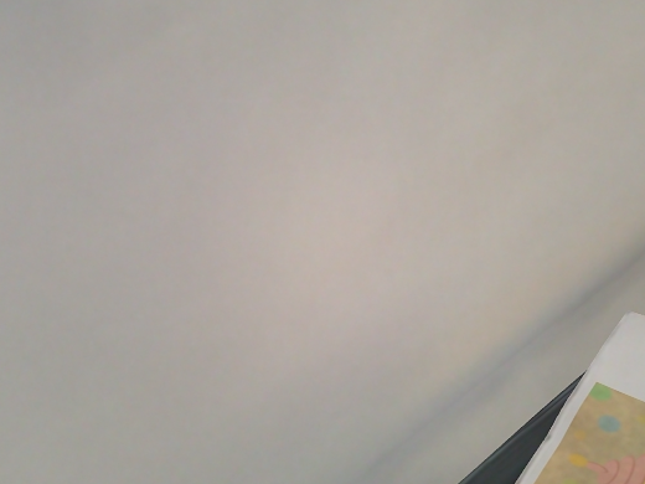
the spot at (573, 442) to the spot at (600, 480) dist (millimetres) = 27
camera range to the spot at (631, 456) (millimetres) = 437
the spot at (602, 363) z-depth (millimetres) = 484
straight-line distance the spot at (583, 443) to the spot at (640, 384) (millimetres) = 52
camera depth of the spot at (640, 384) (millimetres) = 470
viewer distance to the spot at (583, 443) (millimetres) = 449
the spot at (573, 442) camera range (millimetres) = 451
